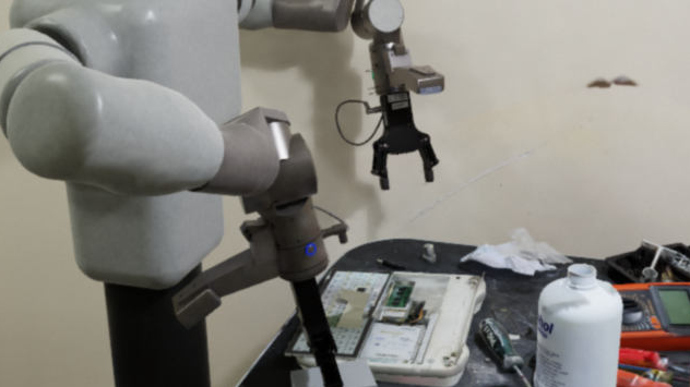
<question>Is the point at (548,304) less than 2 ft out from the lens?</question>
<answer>No</answer>
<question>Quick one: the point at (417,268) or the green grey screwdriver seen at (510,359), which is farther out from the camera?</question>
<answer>The point at (417,268)</answer>
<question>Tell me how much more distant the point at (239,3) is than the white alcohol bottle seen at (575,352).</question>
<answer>Around 1.1 ft</answer>
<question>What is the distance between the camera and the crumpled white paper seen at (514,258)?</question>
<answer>Around 5.2 ft</answer>
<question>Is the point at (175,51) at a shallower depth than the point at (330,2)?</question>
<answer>Yes</answer>
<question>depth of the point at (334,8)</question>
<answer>Around 5.3 ft</answer>
